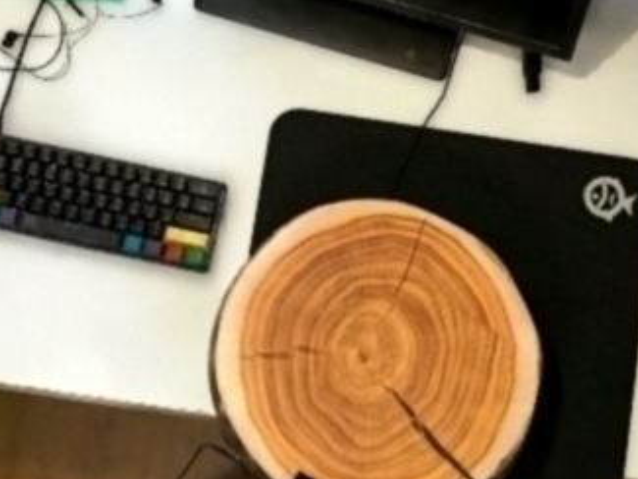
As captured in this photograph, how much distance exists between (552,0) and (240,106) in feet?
1.299

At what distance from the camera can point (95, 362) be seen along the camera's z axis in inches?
84.85

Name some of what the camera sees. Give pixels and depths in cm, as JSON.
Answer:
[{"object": "black keyboard", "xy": [85, 191], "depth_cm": 217.4}, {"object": "round wood-patterned disc", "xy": [440, 346], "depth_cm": 200.7}]

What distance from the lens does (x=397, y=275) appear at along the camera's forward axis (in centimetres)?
202.7

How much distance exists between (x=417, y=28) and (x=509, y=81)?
4.88 inches

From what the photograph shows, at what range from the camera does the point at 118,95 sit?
2.237 meters

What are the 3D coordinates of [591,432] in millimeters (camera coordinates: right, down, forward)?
(305, 216, 2133)

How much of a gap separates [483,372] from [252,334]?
246 mm

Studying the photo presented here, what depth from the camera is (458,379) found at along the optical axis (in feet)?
6.550

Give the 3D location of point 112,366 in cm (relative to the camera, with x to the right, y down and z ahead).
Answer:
(-23.0, 14.1, 215.4)

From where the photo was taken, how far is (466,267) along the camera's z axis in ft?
6.690

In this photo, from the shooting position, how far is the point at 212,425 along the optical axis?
2.882 meters

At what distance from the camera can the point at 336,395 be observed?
6.461 feet

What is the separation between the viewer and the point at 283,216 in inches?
86.49

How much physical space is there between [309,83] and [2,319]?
44.2 cm
